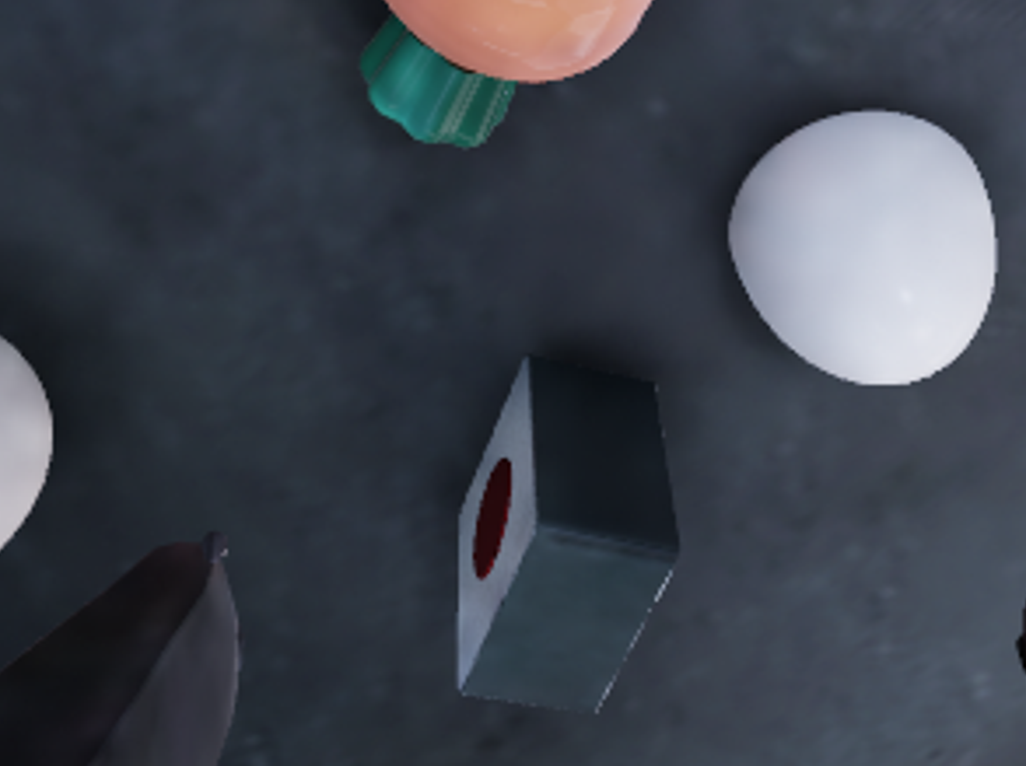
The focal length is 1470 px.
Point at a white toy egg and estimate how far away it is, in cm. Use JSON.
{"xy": [905, 271], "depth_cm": 19.0}
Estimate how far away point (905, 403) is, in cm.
24.1
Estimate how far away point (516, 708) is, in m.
0.273
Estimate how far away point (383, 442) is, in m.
0.233
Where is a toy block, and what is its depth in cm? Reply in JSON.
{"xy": [607, 508], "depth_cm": 20.3}
